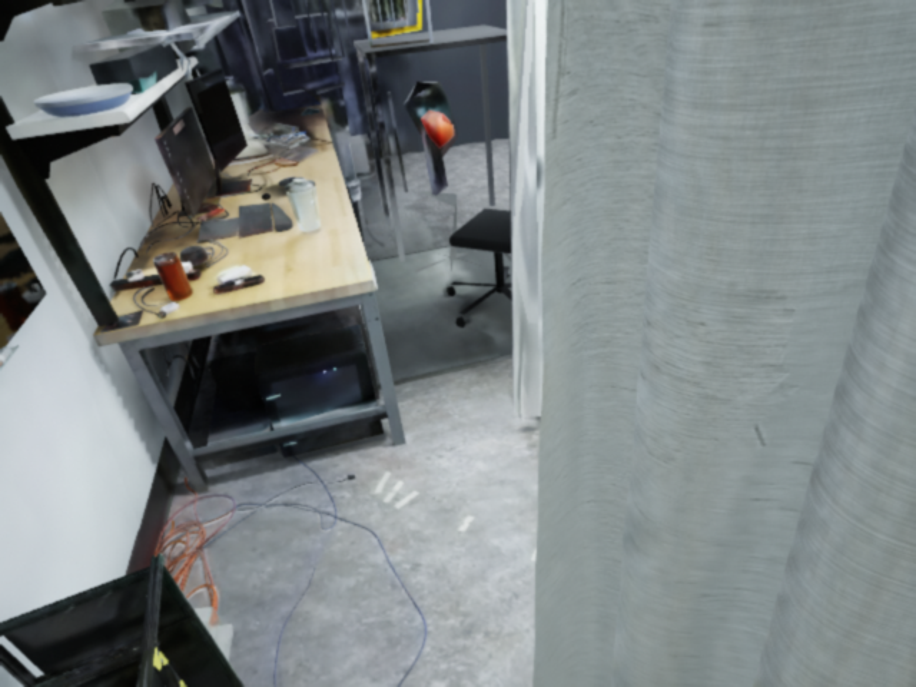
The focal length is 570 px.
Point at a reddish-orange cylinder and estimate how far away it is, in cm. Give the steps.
Position in the image: (182, 289)
Edge pixels: (163, 253), (183, 299)
Size in the image = √((183 - 163)² + (299 - 253)²) = 50 px
True size ≈ 16.6 cm
Distance from the camera = focal length × true size / size in the image = 570 × 16.6 / 50 = 189.2 cm
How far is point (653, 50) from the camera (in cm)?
41.3
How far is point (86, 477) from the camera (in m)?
1.70
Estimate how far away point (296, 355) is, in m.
2.25
